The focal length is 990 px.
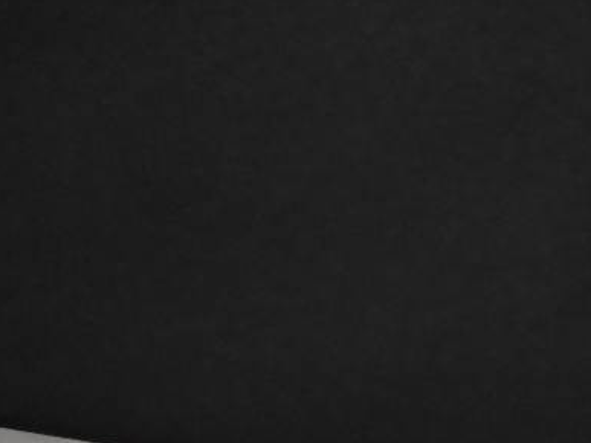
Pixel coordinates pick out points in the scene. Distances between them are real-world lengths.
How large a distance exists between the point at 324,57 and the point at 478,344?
0.091 m

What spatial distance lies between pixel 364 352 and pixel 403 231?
0.033 m

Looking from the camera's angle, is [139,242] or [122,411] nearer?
[122,411]

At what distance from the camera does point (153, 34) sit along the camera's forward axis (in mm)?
271

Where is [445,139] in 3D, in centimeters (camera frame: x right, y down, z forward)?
(3.8, -2.1, 24.7)

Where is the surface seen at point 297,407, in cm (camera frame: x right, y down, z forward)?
(0.0, 4.0, 21.2)

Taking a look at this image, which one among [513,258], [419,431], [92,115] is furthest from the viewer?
[92,115]

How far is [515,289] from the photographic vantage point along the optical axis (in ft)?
0.736

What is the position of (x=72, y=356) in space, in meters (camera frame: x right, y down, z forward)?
(-0.049, 0.030, 0.222)

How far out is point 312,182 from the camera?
0.243 metres

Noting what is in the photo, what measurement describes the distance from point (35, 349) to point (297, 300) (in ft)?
0.192

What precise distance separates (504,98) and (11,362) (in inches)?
5.36

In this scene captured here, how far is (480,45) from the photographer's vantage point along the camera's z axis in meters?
0.263

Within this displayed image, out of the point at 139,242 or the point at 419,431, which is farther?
the point at 139,242

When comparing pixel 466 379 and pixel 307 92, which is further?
pixel 307 92

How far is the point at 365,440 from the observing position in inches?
8.18

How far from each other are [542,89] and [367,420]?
0.102 m

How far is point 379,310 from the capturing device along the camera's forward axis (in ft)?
0.733

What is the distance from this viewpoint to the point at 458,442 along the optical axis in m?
0.206

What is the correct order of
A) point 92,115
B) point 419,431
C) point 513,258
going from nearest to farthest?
1. point 419,431
2. point 513,258
3. point 92,115

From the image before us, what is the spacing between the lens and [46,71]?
265 millimetres

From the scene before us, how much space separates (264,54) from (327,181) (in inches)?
1.75

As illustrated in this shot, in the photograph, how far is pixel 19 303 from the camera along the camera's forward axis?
0.229 metres
